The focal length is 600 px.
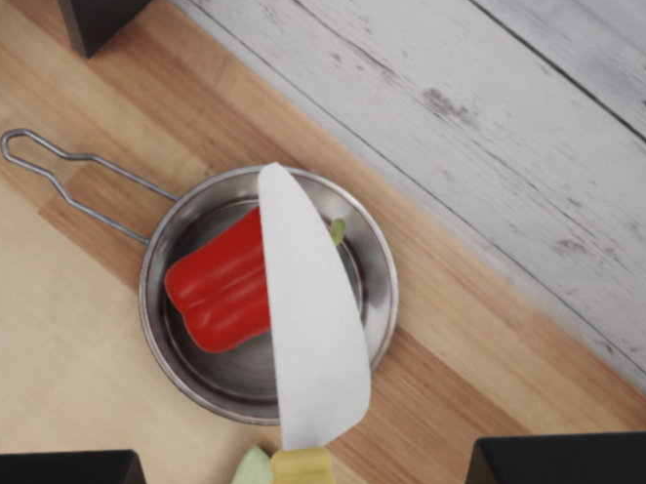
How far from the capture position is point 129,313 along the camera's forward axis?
240 millimetres

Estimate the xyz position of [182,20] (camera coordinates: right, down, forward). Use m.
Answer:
(-0.063, -0.100, 0.270)

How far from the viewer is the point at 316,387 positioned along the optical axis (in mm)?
157

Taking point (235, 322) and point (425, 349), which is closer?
point (235, 322)

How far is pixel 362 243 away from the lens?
0.826 feet

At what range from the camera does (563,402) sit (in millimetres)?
272

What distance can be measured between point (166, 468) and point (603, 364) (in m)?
0.199

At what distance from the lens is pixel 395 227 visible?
10.68 inches

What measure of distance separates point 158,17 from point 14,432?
184 millimetres

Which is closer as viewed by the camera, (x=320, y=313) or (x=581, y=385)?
(x=320, y=313)

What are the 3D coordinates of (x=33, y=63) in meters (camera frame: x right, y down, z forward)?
(-0.123, -0.075, 0.251)

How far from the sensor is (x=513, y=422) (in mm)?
265

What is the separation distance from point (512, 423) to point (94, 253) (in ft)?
0.633

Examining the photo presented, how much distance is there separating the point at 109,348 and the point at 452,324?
146 millimetres

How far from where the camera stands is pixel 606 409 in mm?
276

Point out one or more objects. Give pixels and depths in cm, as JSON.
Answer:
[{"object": "knife", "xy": [308, 405], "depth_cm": 15.5}]

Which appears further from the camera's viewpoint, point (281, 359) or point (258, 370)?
point (258, 370)

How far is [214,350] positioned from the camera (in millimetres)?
213
